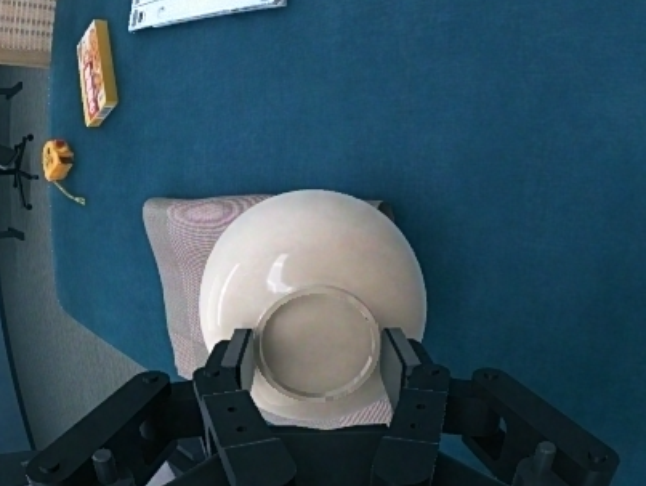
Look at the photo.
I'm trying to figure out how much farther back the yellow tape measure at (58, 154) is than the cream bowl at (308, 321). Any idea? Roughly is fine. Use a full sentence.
The additional distance from the camera to the yellow tape measure at (58, 154), beyond the cream bowl at (308, 321), is 47 cm.
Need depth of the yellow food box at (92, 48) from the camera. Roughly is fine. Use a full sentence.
The yellow food box at (92, 48) has a depth from the camera of 55 cm.
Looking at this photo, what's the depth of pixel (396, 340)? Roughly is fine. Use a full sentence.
The distance between the camera and pixel (396, 340) comes out to 16 cm.
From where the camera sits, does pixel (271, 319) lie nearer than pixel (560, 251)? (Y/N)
Y.
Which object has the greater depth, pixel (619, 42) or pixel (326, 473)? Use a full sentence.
When pixel (619, 42) and pixel (326, 473) are compared by camera distance, the farther is pixel (619, 42).
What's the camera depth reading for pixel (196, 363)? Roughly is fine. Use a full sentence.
From where the picture was taken, pixel (196, 363) is about 49 cm away.
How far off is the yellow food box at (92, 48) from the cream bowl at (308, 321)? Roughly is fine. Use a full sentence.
The cream bowl at (308, 321) and the yellow food box at (92, 48) are 60 cm apart.
